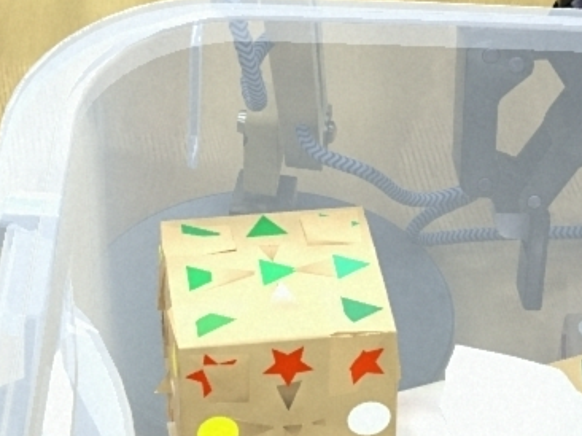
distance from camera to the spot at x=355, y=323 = 21.3 in
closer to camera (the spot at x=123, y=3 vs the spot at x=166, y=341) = the spot at x=166, y=341
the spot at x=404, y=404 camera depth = 23.7 in
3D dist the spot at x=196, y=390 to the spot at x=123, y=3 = 19.8 in
